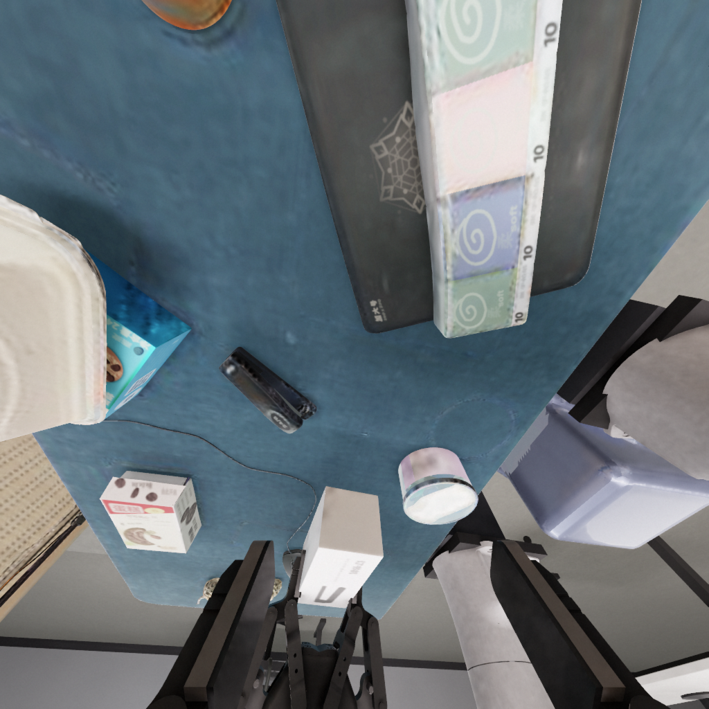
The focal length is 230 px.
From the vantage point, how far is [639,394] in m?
0.250

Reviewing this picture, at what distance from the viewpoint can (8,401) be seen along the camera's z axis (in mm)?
161

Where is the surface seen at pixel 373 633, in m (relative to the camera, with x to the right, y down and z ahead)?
(0.019, 0.285, 0.231)

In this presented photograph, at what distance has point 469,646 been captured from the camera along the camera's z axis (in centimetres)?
38.2

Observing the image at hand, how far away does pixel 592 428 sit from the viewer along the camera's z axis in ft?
1.392

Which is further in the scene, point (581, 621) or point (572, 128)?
point (572, 128)

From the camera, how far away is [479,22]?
0.400 ft

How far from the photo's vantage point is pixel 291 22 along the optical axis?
0.150 meters

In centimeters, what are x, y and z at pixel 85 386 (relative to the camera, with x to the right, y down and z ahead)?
(-23.3, 2.7, 19.6)

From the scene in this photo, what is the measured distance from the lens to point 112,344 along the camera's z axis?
206mm

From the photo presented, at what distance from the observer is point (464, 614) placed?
407 millimetres

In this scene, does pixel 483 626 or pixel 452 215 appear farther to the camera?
pixel 483 626

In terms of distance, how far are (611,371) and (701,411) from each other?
0.252 feet

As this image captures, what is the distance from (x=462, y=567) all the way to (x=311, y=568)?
40.9 cm

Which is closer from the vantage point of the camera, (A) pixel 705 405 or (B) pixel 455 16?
(B) pixel 455 16

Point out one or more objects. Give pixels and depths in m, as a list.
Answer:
- black stapler (242, 371): 0.243 m
- white box (338, 562): 0.208 m
- round tub (414, 466): 0.328 m

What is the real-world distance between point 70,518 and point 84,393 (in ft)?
3.890

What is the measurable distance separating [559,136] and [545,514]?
57.6cm
